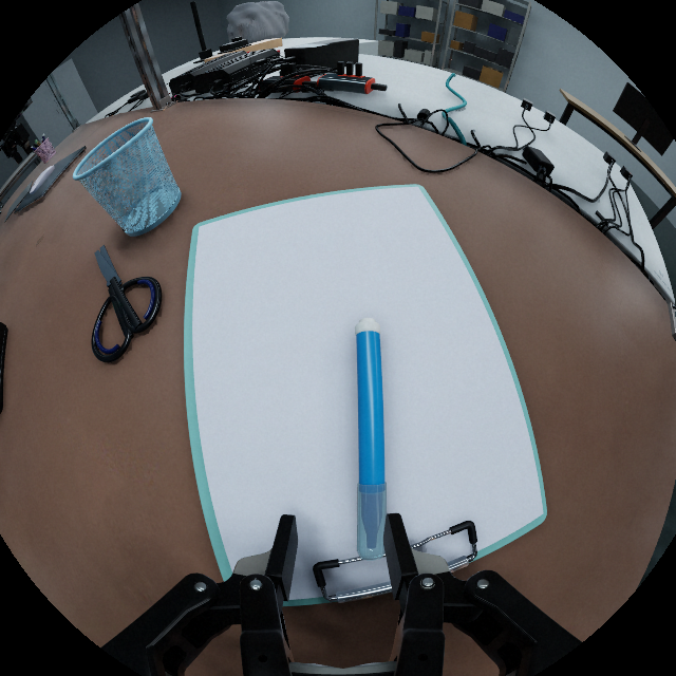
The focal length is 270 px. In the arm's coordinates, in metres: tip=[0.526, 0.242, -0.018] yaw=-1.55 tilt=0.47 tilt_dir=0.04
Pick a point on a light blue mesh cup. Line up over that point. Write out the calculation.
Light blue mesh cup: at (158, 201)
Where the gripper would land: (340, 512)
Offset right in the picture ~ -0.179 m
Offset up in the picture ~ 0.246 m
Picture right, in the arm's axes = (cos(yaw), sin(yaw)) = (cos(-1.55), sin(-1.55)) = (0.021, -1.000)
Picture up, in the arm's axes = (-sin(yaw), cos(yaw)) = (1.000, 0.021)
Move = offset right * picture right + offset up * picture up = -0.179 * (0.021, -1.000) + 0.246 * (1.000, 0.021) = (0.242, 0.184) m
New position = tip + move = (0.526, 0.242) + (0.242, 0.184) = (0.768, 0.426) m
Length of the move = sqrt(0.242**2 + 0.184**2) = 0.304 m
Lined up already (within 0.02 m)? 0.304 >= 0.02, so no
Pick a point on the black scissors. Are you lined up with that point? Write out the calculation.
Black scissors: at (105, 265)
Where the gripper would land: (340, 512)
Offset right in the picture ~ -0.248 m
Offset up in the picture ~ 0.191 m
Picture right, in the arm's axes = (cos(yaw), sin(yaw)) = (cos(-1.55), sin(-1.55)) = (0.021, -1.000)
Picture up, in the arm's axes = (-sin(yaw), cos(yaw)) = (1.000, 0.021)
Move = offset right * picture right + offset up * picture up = -0.248 * (0.021, -1.000) + 0.191 * (1.000, 0.021) = (0.186, 0.252) m
New position = tip + move = (0.526, 0.242) + (0.186, 0.252) = (0.712, 0.494) m
Length of the move = sqrt(0.186**2 + 0.252**2) = 0.313 m
Lined up (within 0.02 m)? 0.313 >= 0.02, so no
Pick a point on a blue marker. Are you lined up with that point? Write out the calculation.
Blue marker: at (372, 336)
Where the gripper would land: (340, 512)
Offset right in the picture ~ 0.018 m
Offset up in the picture ~ 0.102 m
Picture right, in the arm's axes = (cos(yaw), sin(yaw)) = (cos(-1.55), sin(-1.55)) = (0.021, -1.000)
Picture up, in the arm's axes = (-sin(yaw), cos(yaw)) = (1.000, 0.021)
Move = offset right * picture right + offset up * picture up = 0.018 * (0.021, -1.000) + 0.102 * (1.000, 0.021) = (0.102, -0.016) m
New position = tip + move = (0.526, 0.242) + (0.102, -0.016) = (0.628, 0.226) m
Length of the move = sqrt(0.102**2 + (-0.016)**2) = 0.103 m
Lined up (within 0.02 m)? 0.103 >= 0.02, so no
